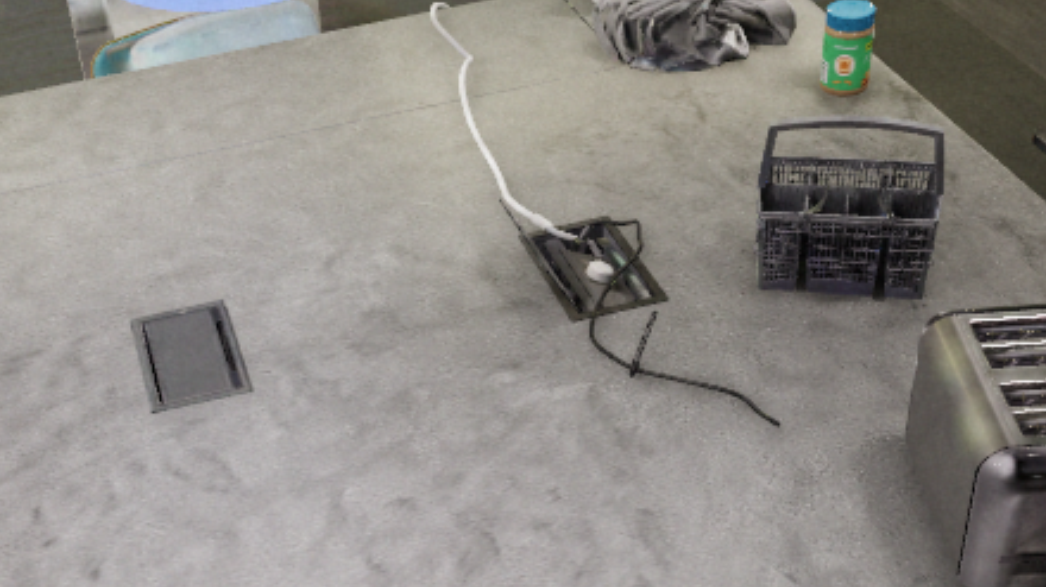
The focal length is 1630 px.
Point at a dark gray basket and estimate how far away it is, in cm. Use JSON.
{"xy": [842, 255], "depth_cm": 207.9}
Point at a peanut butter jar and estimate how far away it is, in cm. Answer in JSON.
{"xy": [847, 48], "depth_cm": 247.0}
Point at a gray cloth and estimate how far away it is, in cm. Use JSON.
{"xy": [678, 1], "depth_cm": 266.3}
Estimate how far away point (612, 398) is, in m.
2.011
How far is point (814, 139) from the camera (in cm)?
243.7
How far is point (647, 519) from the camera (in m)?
1.834
